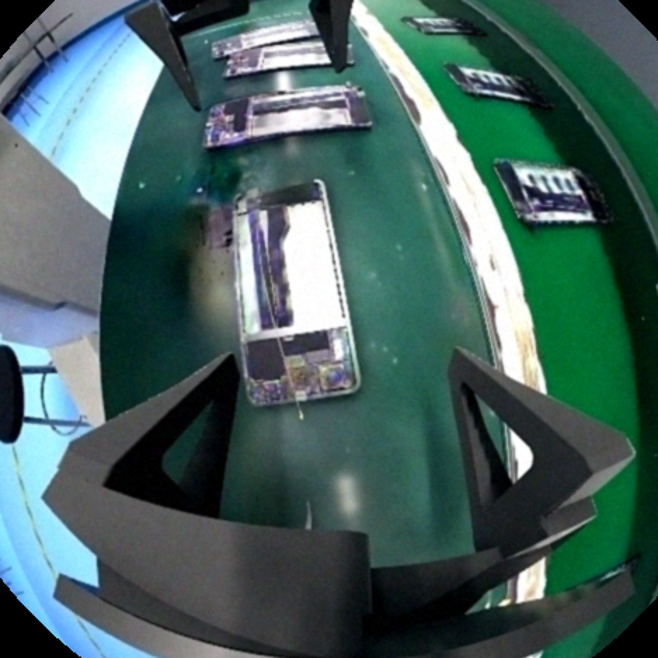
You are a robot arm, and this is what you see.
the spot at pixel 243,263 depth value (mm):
203
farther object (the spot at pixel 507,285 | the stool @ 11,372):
stool @ 11,372
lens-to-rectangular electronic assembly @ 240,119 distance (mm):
228
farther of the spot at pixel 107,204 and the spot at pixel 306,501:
spot at pixel 107,204
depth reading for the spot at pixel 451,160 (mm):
219
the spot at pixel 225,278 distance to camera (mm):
206
